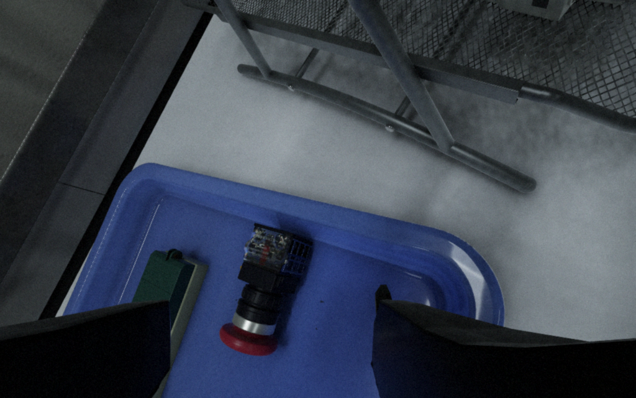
> Is the surface at <384, 76> found on the right side of the jaws from the camera's view?
[A] Yes
[B] No
[A]
> Which horizontal and vertical shift centers the end effector on the silver mesh rack seen at <420, 69>?
[A] right by 2.3 inches, then up by 3.9 inches
[B] left by 2.3 inches, then up by 3.9 inches
[C] left by 2.3 inches, then down by 3.9 inches
[D] right by 2.3 inches, then down by 3.9 inches
[A]
> Is the silver mesh rack seen at <420, 69> still farther away than 3 inches along the line the tool tip is pointing?
[A] Yes
[B] No
[B]
> Compute the lateral displacement of the surface at <240, 390> from the center of the fingertips.
[A] right by 1.8 inches
[B] left by 1.8 inches
[B]
> How does the arm need to move the fingertips, in the gripper frame, to reach the surface at <384, 47>?
[A] right by 1.5 inches, then up by 4.0 inches, then forward by 1.3 inches
[B] right by 1.5 inches, then down by 4.0 inches, then forward by 1.3 inches
[C] left by 1.5 inches, then down by 4.0 inches, then forward by 1.3 inches
[D] left by 1.5 inches, then up by 4.0 inches, then forward by 1.3 inches
[A]
> Using the camera on the wrist, should the hand be nudged up or down to point right at the surface at <240, 390>?
[A] up
[B] down
[B]
> How far should I advance the hand so its fingertips are level with the surface at <240, 390>?
[A] 4.9 inches
[B] 3.1 inches
[C] 1.9 inches
[A]
